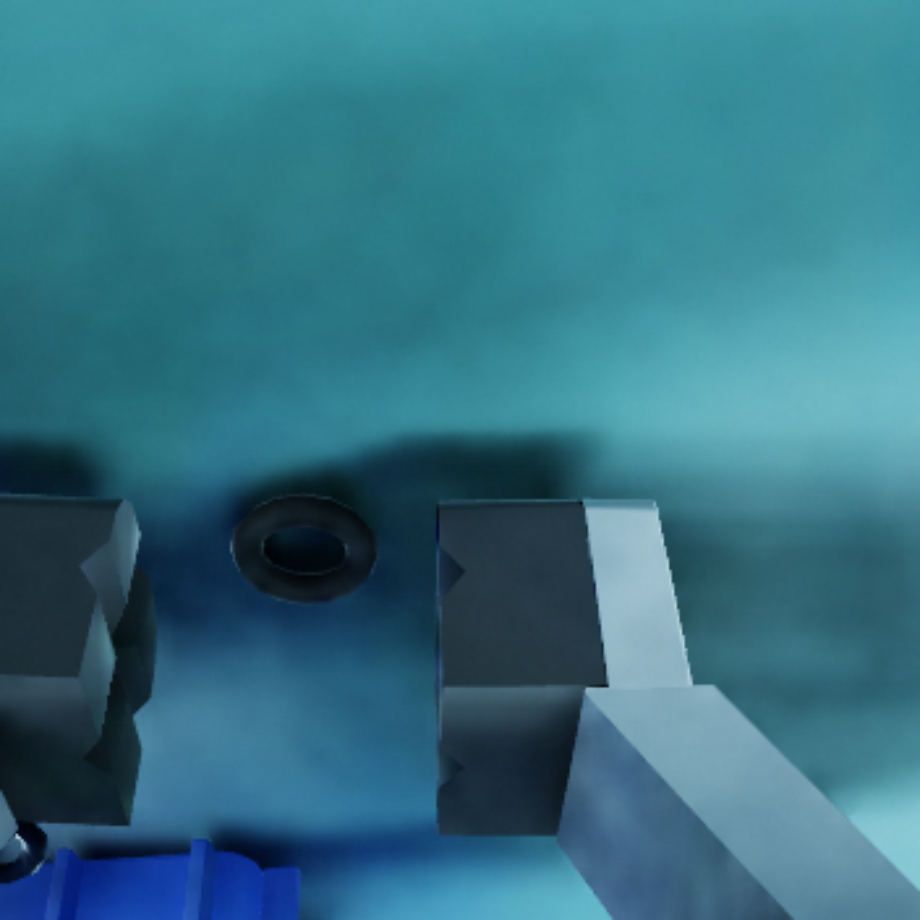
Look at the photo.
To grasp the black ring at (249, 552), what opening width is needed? 1.1 centimeters
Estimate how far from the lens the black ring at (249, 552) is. 9.4 centimeters
